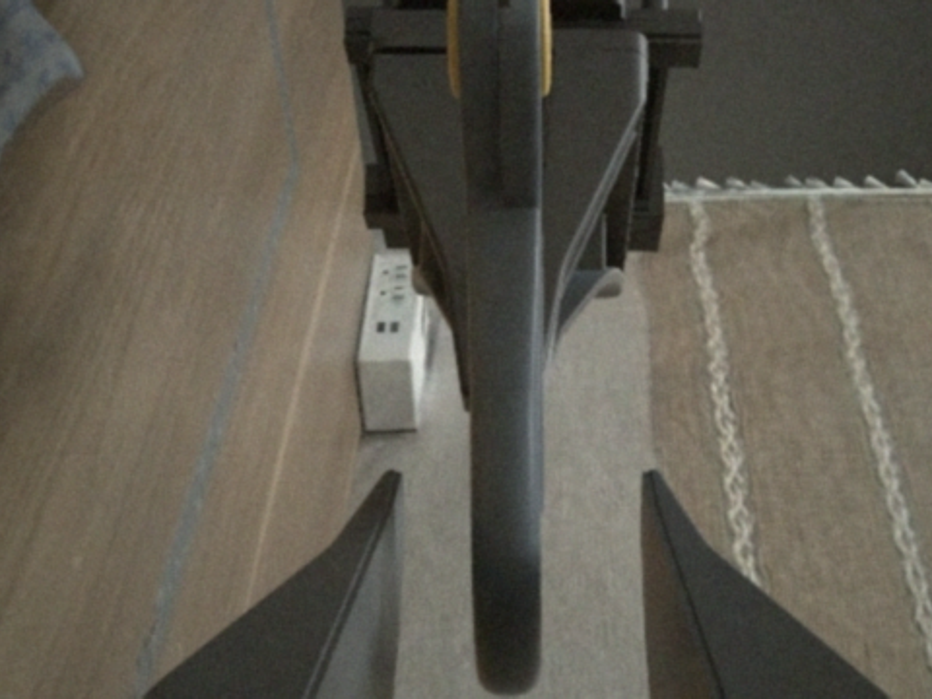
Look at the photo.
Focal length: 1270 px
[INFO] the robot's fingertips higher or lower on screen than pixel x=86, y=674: higher
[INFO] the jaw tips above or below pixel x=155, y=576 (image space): above
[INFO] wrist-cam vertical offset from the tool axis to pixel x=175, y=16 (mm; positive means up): 58
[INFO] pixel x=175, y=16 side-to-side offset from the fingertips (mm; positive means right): -149
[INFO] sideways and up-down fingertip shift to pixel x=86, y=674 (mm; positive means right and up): [-146, -141]
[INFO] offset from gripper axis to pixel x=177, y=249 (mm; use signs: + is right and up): [-147, -33]
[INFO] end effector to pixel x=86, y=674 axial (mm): 172
